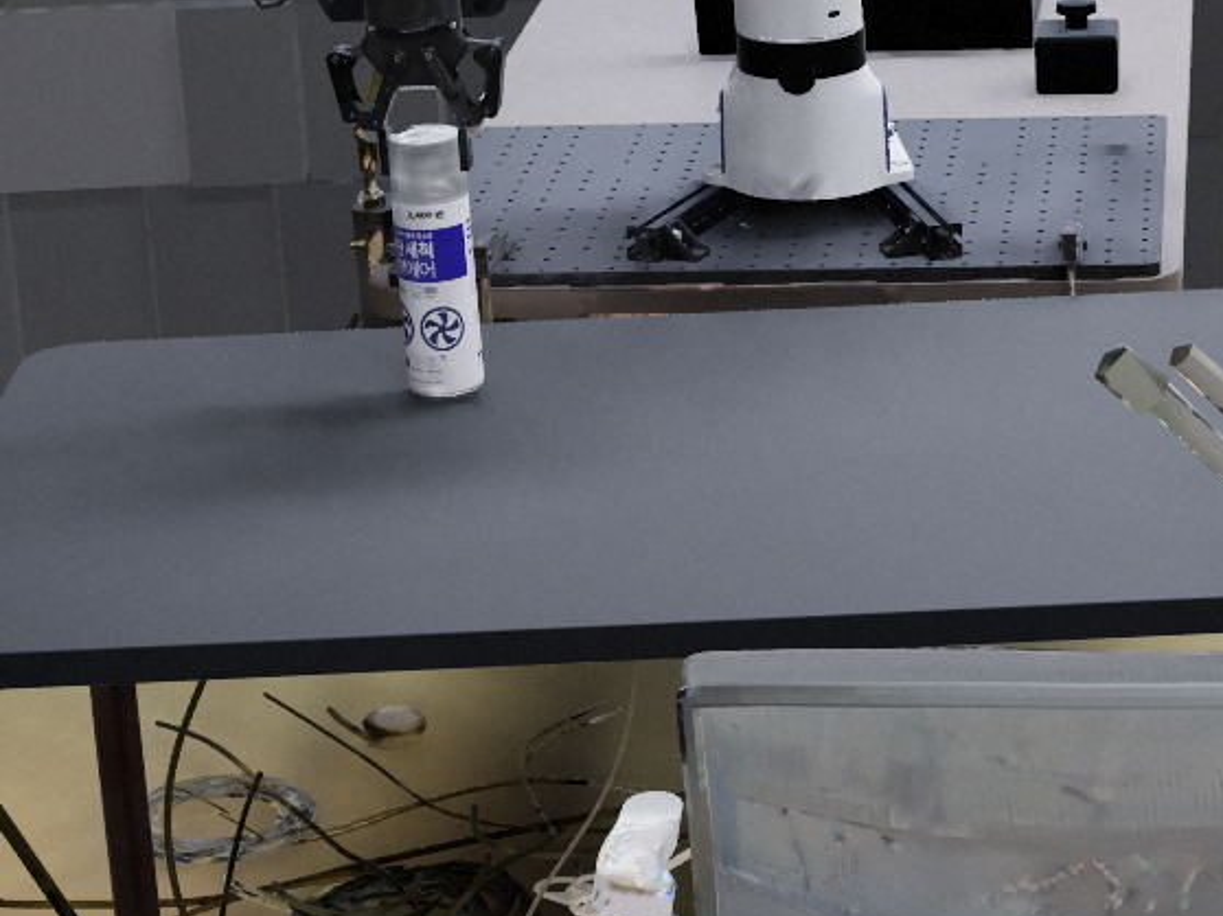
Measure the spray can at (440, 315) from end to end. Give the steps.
Actual span: about 15.9 cm
Endpoints: (430, 206), (448, 398)
Span in the image = sqrt((448 - 430)^2 + (398 - 206)^2) = 193 px
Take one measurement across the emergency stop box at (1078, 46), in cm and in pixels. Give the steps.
Actual span: about 8.2 cm
Endpoints: (1034, 46), (1119, 46)
Span in the image = 1119 - 1034 = 85 px
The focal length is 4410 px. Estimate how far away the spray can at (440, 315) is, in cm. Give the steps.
Distance from the camera = focal length * actual span / span in the image = 4410 * 15.9 / 193 = 363.3 cm
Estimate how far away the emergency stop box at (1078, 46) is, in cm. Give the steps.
Distance from the camera = focal length * actual span / span in the image = 4410 * 8.2 / 85 = 425.4 cm
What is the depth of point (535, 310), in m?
3.74
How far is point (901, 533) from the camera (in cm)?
316.5
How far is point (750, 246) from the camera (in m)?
3.79
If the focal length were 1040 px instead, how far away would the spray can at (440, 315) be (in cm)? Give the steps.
Distance from the camera = focal length * actual span / span in the image = 1040 * 15.9 / 193 = 85.7 cm
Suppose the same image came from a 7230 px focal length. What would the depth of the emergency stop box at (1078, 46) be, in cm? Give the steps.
Distance from the camera = focal length * actual span / span in the image = 7230 * 8.2 / 85 = 697.5 cm
